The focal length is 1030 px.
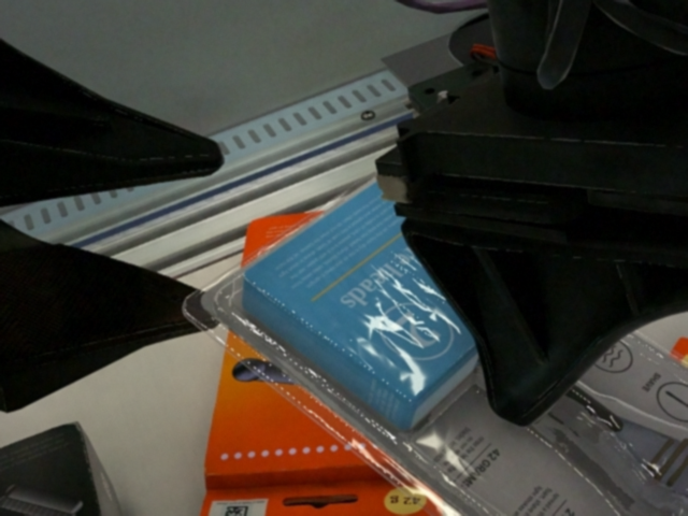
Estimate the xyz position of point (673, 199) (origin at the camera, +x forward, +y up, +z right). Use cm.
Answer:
(20.8, 1.2, 6.7)

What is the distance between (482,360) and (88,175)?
0.399 ft

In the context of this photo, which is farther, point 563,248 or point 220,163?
point 220,163

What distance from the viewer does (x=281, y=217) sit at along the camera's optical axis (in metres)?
0.559

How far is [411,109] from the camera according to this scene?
664 mm

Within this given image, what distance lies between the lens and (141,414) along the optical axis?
1.635 ft

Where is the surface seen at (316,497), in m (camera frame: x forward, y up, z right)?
(0.422, -0.098, -0.011)

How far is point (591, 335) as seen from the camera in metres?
0.258

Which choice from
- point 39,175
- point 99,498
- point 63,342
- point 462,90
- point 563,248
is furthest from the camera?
point 99,498

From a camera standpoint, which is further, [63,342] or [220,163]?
[63,342]

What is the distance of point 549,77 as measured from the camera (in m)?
0.168

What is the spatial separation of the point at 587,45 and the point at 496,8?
24 millimetres

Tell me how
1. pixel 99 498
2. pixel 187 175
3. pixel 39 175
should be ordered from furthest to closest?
pixel 99 498, pixel 187 175, pixel 39 175

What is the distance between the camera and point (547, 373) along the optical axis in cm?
27.6

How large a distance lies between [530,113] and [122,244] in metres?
0.423

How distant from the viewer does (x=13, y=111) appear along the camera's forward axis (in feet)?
0.936

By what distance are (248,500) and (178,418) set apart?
0.265ft

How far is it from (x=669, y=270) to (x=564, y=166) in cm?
4.1

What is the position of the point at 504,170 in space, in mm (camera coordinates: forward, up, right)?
(221, 19, 34)

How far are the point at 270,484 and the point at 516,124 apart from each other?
25.2 cm

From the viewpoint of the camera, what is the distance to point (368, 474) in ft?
1.388

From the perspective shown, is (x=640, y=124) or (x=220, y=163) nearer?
(x=640, y=124)

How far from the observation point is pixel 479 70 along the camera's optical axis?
66.6 centimetres
